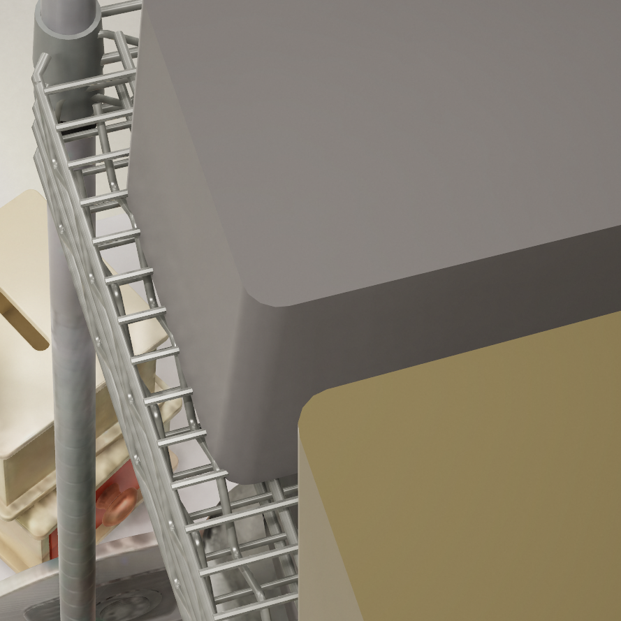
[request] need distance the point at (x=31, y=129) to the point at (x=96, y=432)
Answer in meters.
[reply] Approx. 1.29 m.
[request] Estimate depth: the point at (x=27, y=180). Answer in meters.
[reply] Approx. 2.91 m.
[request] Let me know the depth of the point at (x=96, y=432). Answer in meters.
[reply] Approx. 1.70 m.
